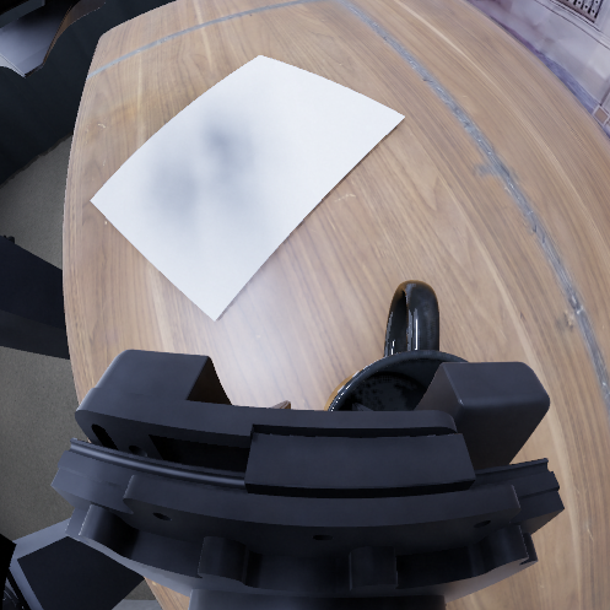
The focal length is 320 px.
camera range gap point (236,64) over point (482,327) (centimeters):
10.2
distance from point (236,64) to the white paper at (236,179) (centimeters):
20.9
the white paper at (236,179) distance from lens (centimeters):
28.0
